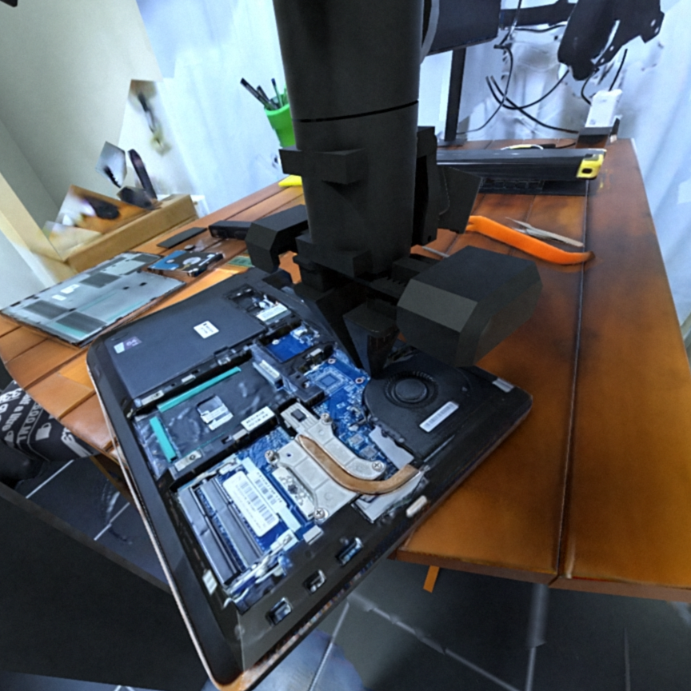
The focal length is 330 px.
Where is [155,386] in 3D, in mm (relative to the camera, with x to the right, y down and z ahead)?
(-160, 38, 266)

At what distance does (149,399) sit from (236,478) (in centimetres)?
11.2

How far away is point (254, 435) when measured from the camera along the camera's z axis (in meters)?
0.221

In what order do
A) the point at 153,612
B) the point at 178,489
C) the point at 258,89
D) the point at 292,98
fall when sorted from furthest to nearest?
the point at 258,89, the point at 153,612, the point at 178,489, the point at 292,98

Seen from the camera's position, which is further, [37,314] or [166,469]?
[37,314]

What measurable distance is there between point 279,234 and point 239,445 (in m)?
0.143

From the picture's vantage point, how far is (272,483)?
19.3 centimetres

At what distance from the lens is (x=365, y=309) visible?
0.650 feet

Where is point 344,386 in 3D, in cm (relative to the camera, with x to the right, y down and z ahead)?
(-0.2, 3.7, 26.0)

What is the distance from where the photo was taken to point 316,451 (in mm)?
201

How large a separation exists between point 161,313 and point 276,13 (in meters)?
0.294

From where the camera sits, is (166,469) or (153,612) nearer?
(166,469)

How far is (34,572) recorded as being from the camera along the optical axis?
1.083 feet

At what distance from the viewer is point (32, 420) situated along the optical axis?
39.2cm

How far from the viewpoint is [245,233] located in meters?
0.603

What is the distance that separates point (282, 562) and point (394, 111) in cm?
20.6

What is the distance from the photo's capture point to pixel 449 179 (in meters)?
0.197
